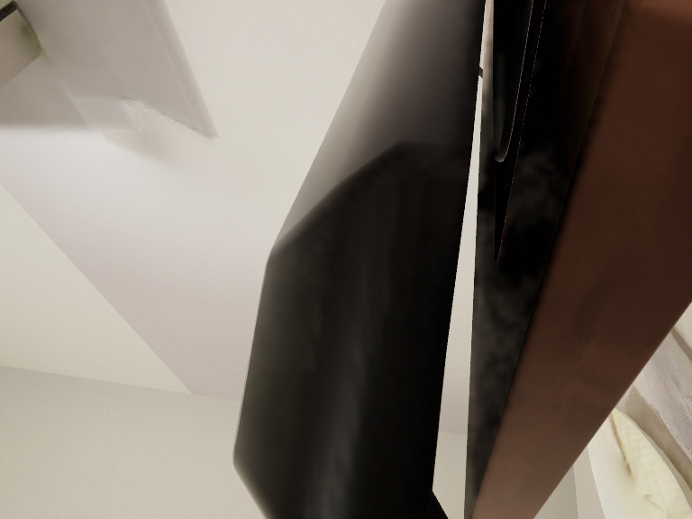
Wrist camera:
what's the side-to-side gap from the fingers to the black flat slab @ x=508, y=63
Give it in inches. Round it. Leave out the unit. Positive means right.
1
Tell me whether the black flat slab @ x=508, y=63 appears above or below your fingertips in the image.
above
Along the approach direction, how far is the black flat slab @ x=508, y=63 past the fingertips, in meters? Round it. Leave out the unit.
0.03
